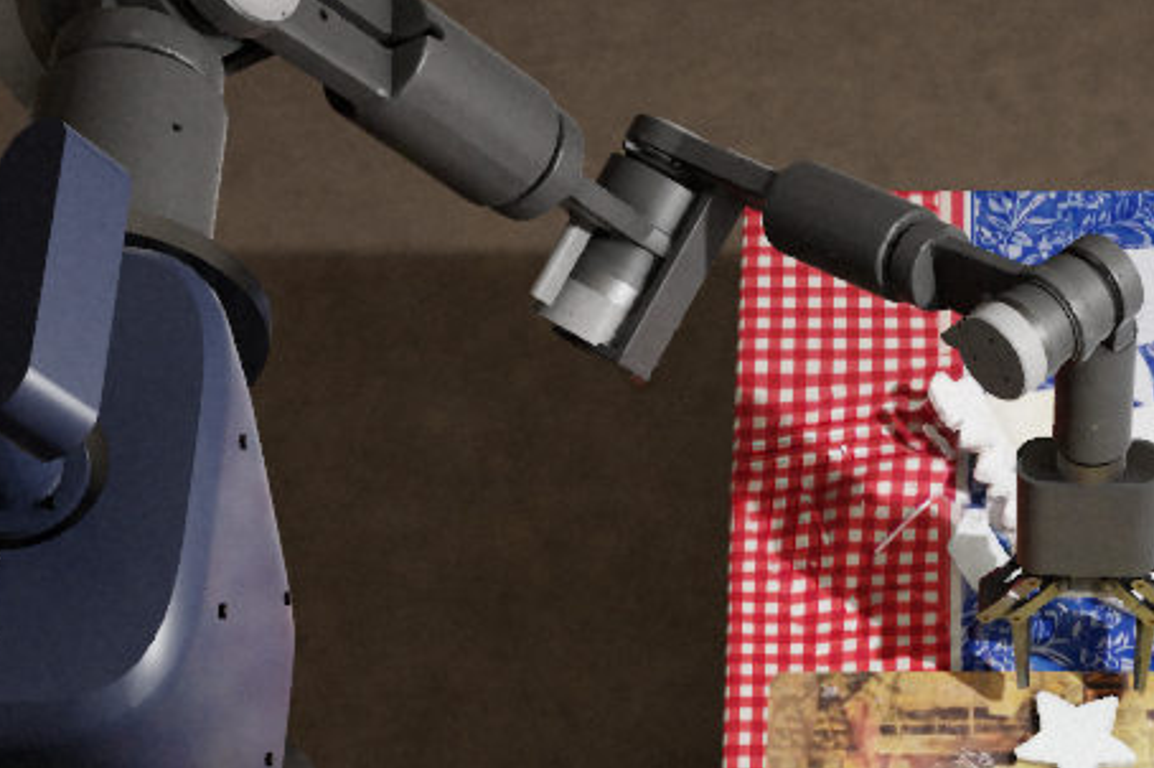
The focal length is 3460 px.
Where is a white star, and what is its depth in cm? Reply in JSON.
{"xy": [1084, 728], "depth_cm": 225.6}
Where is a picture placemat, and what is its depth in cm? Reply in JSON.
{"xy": [878, 764], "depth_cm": 225.7}
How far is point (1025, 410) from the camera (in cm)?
238.2
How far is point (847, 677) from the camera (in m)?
2.289
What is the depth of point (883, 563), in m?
2.333
